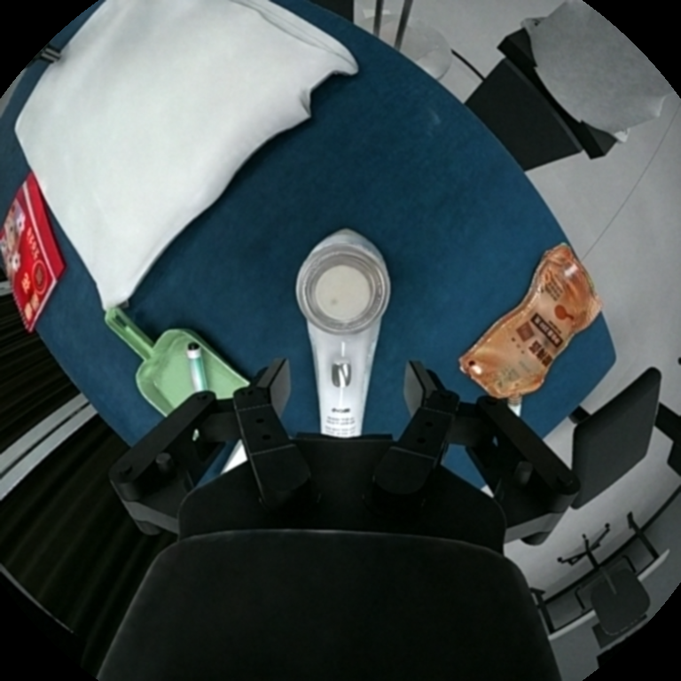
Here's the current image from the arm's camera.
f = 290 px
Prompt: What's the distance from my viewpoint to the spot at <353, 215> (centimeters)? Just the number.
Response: 24.0

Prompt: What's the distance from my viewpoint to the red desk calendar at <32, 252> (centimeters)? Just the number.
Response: 23.6

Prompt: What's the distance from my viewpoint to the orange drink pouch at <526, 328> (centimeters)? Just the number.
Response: 25.6

